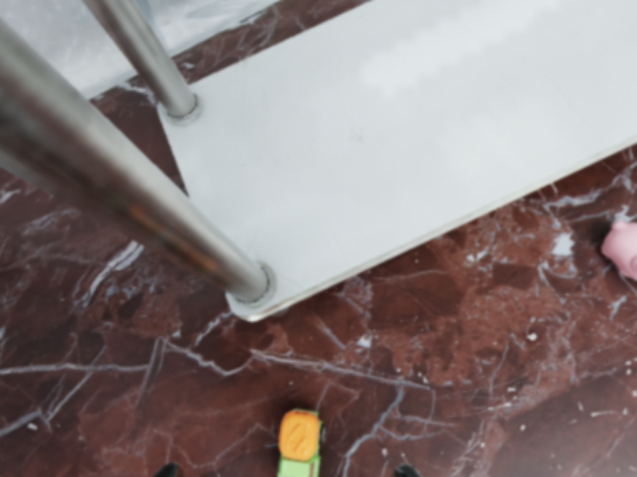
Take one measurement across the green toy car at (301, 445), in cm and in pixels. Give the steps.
Real span ≈ 2.6 cm
Edge pixels: (278, 443), (318, 448)
Span in pixels = √((318 - 278)² + (448 - 443)²) = 40 px
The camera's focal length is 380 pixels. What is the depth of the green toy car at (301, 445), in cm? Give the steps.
Depth = focal length · real span / span in pixels = 380 · 2.6 / 40 = 24.7 cm
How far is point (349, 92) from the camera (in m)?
0.286
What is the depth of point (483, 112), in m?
0.267
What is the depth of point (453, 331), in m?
0.292
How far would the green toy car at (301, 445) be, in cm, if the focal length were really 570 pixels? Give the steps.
Depth = focal length · real span / span in pixels = 570 · 2.6 / 40 = 37.0 cm
